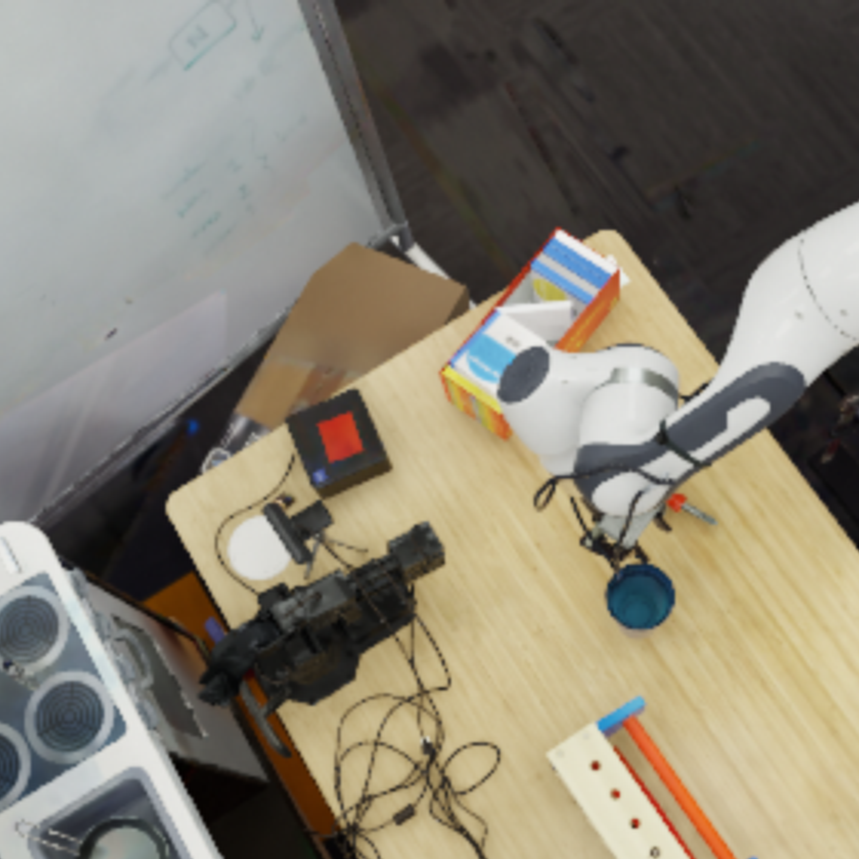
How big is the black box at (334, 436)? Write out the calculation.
Physical span: about 12.4 cm
Edges: (320, 402), (355, 484)
Span in pixels = sqrt((355 - 320)^2 + (484 - 402)^2) = 89 px
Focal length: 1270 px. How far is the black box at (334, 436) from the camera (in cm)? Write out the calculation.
Depth = focal length * physical span / span in pixels = 1270 * 12.4 / 89 = 176.9 cm
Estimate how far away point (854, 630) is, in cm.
164.2
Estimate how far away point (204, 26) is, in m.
1.767
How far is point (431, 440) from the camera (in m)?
1.770
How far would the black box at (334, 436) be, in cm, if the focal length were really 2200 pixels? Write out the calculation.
Depth = focal length * physical span / span in pixels = 2200 * 12.4 / 89 = 306.5 cm
